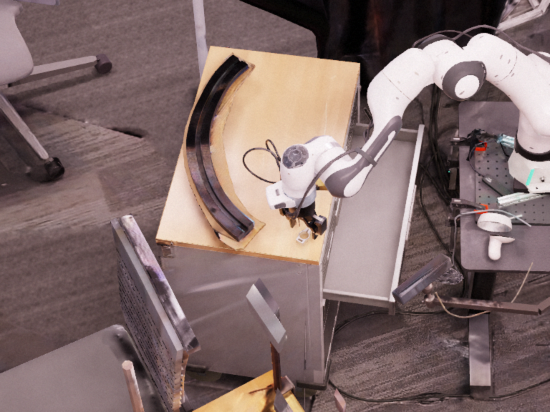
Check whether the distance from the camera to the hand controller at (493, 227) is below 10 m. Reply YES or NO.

YES

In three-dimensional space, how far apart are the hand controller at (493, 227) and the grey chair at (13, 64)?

1.77 m

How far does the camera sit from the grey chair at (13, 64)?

5.12 m

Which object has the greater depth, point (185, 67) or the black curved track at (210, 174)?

point (185, 67)

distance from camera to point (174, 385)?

3.98 m

